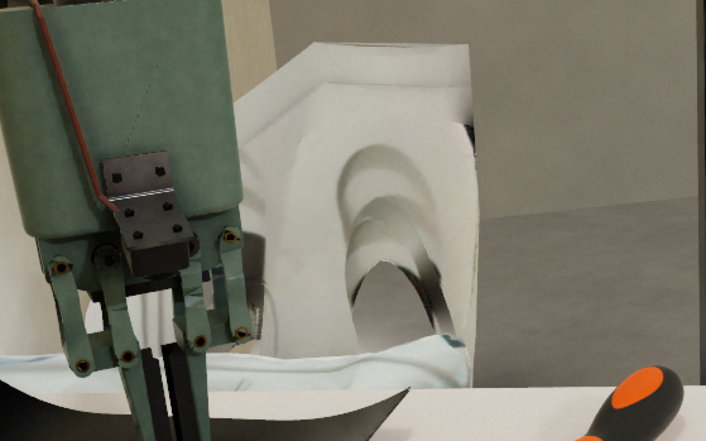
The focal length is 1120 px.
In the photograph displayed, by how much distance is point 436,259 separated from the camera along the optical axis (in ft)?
3.631

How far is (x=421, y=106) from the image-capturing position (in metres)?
1.102

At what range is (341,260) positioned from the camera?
3.683ft

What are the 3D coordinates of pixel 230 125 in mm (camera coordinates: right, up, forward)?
(-53, 41, 505)

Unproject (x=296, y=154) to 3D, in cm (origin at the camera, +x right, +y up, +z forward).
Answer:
(-5.5, 6.3, 111.8)

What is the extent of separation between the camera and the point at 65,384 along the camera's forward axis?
942mm

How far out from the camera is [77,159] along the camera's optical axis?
1.574 ft

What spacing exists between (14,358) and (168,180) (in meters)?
0.602

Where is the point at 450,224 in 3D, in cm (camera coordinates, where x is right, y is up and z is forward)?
(9.6, -0.4, 110.0)

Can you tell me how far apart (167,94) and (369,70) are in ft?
2.130

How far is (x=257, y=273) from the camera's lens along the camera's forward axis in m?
1.115

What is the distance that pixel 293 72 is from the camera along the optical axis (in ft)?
3.701

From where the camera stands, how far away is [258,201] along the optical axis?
3.657 ft

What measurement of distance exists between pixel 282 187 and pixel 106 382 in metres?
0.281

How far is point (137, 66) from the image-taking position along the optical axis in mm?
480
